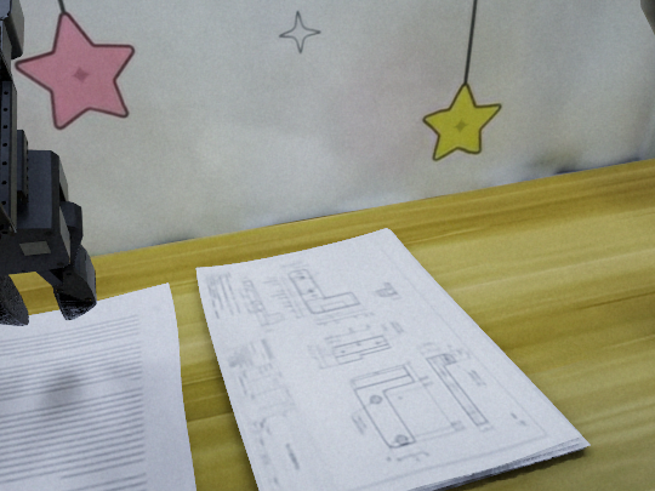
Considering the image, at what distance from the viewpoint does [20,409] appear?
1.428 feet

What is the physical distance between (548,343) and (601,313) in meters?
0.068

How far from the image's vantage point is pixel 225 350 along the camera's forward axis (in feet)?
1.563

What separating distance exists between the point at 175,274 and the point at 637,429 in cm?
42.0

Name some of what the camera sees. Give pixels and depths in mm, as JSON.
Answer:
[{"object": "white drawing sheet", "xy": [326, 326], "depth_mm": 502}]

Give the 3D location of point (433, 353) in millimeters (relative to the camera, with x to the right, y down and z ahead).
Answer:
(83, 85, 471)

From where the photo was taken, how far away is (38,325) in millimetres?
524

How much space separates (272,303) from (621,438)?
0.285 metres

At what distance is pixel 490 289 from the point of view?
564 mm

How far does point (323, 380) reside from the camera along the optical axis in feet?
1.465

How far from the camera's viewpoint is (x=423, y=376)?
0.449 metres

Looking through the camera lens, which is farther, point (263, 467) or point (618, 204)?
point (618, 204)

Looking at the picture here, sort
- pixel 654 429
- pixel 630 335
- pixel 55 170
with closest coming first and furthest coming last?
1. pixel 55 170
2. pixel 654 429
3. pixel 630 335

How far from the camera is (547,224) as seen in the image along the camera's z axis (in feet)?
2.182

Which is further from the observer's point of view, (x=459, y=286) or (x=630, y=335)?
(x=459, y=286)

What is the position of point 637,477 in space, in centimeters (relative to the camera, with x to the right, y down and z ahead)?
(19.4, 14.6, 38.7)

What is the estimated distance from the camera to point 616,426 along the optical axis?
423 mm

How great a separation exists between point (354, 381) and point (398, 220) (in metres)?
0.279
